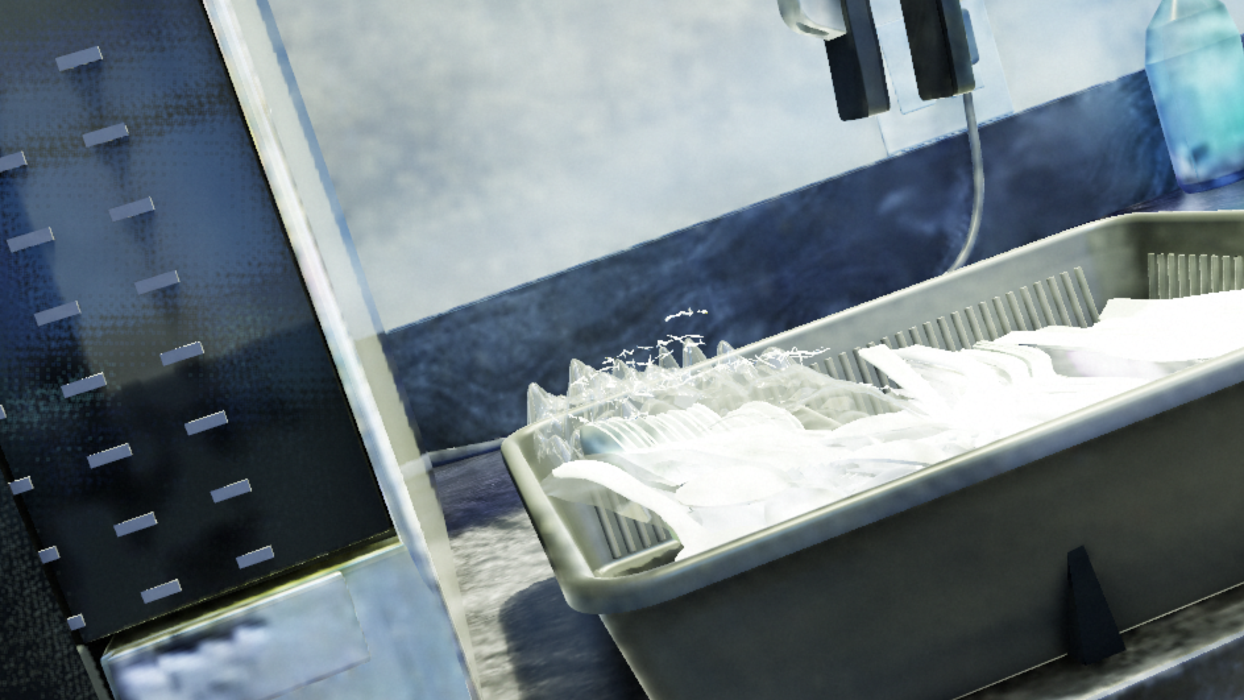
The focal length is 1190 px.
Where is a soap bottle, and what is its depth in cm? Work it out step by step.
Position in the image: (1218, 87)
Edge pixels: (1145, 70), (1242, 46)
Span in the image = √((1242 - 1145)² + (70 - 46)²) = 100 px
True span ≈ 7.3 cm
Distance from the camera = focal length · true span / span in the image = 1190 · 7.3 / 100 = 86.9 cm
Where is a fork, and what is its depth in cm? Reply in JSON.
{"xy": [923, 390], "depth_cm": 44.8}
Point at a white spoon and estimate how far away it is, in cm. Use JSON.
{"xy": [629, 484], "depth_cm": 38.5}
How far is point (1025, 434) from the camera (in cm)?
30.2
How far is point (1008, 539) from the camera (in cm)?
31.4
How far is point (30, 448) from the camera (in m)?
0.309
